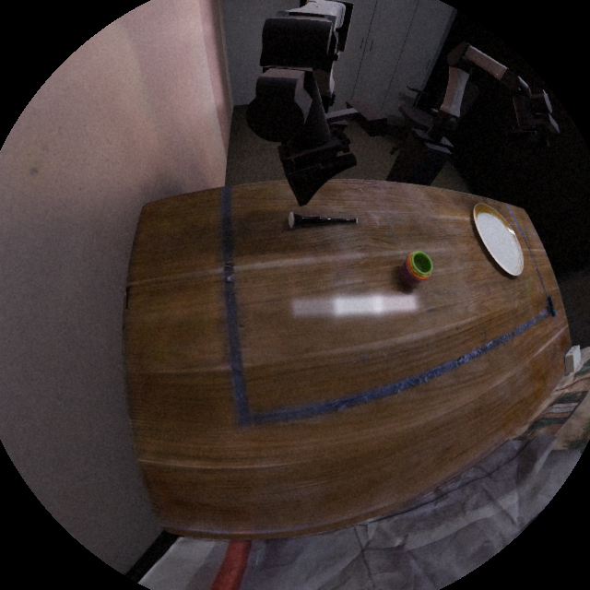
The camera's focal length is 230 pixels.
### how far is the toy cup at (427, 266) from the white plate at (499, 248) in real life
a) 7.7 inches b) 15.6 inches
b

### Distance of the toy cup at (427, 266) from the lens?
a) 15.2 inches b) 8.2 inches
a

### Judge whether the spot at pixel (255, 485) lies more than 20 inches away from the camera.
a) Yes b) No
b

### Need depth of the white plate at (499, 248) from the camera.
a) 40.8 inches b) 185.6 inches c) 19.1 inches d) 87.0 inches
c

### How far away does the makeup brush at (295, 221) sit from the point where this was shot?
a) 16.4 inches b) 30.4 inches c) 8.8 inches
a

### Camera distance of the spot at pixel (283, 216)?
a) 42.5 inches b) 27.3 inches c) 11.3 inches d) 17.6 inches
d

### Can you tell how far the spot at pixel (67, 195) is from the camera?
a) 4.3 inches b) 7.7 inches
b

